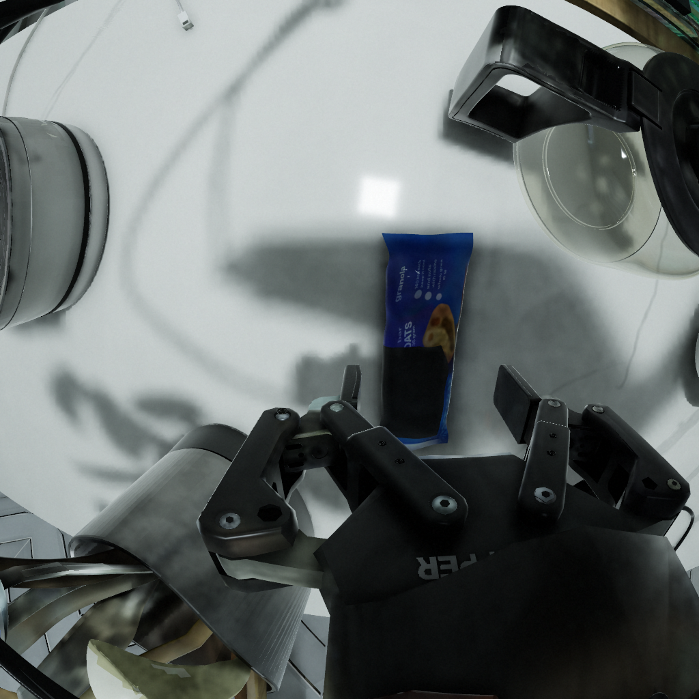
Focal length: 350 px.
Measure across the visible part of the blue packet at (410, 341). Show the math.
True size ≈ 4.4 cm
Opposite edges: (382, 341), (455, 342)
Apparent size = √((455 - 382)² + (342 - 341)²) = 73 px
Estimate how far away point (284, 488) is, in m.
0.111
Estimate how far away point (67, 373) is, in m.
0.237
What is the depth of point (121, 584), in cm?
12.3
